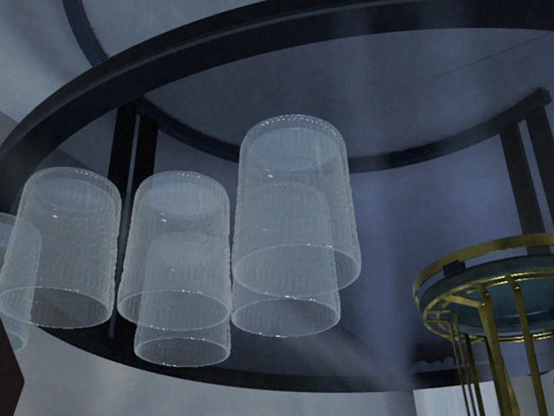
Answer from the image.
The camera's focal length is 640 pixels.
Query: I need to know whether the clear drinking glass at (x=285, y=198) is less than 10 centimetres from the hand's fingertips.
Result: no
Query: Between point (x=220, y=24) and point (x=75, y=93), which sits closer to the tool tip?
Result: point (x=220, y=24)
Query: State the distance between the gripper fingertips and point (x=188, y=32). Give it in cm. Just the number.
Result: 28.4
